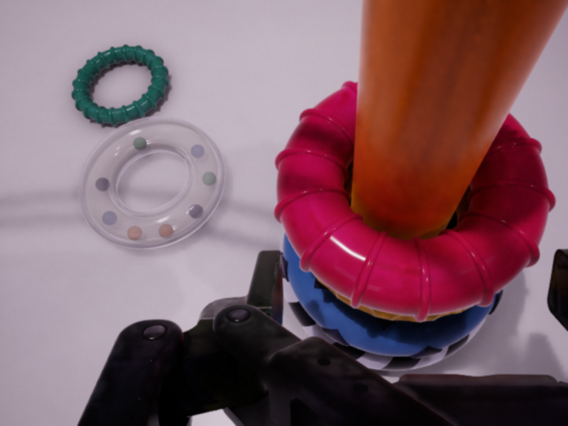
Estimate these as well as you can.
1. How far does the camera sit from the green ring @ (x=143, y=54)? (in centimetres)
31.8
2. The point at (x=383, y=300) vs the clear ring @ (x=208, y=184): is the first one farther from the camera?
No.
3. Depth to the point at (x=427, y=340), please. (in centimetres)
18.7
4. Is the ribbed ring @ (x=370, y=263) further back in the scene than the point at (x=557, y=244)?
No.
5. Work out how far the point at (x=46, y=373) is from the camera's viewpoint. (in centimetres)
24.2
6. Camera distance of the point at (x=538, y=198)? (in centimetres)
15.4
